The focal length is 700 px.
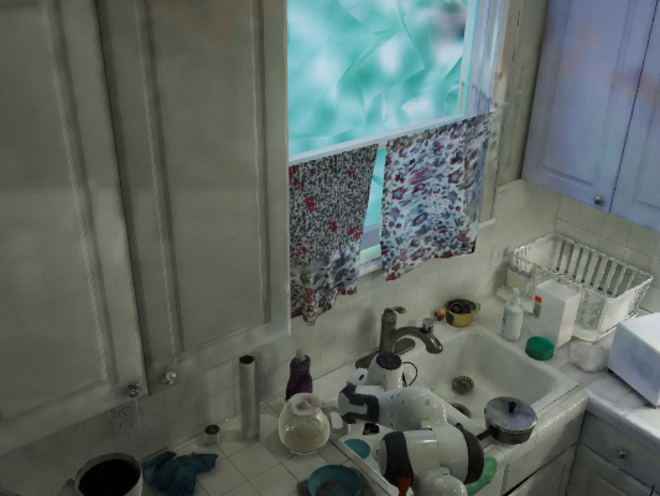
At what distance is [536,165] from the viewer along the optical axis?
8.538ft

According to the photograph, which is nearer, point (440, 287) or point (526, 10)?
point (526, 10)

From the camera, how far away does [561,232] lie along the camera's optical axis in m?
2.971

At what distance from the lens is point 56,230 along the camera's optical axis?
4.141 feet

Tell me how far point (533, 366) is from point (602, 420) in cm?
28.4

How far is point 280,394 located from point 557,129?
1.344 meters

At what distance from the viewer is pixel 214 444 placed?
2.074 m

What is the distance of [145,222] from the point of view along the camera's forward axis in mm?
1363

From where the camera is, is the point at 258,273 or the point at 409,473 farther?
the point at 258,273

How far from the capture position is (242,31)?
4.378 feet

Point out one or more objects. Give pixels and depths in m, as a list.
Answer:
- dish rack (611, 308): 2.534 m
- white boxy appliance (655, 372): 2.202 m
- white box (559, 327): 2.487 m
- counter drawer (617, 449): 2.283 m
- glass coffee pot (300, 425): 1.989 m
- cabinet door (608, 70): 2.268 m

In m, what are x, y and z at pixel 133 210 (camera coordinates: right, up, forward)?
(-0.375, 0.072, 1.336)

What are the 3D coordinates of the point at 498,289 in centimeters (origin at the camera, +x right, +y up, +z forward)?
(69.2, -17.1, 285.8)

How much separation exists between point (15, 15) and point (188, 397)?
4.075 ft

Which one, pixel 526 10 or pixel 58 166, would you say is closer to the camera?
pixel 58 166

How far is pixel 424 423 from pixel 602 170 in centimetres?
135.5

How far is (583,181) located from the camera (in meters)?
2.463

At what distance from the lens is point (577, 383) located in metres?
2.352
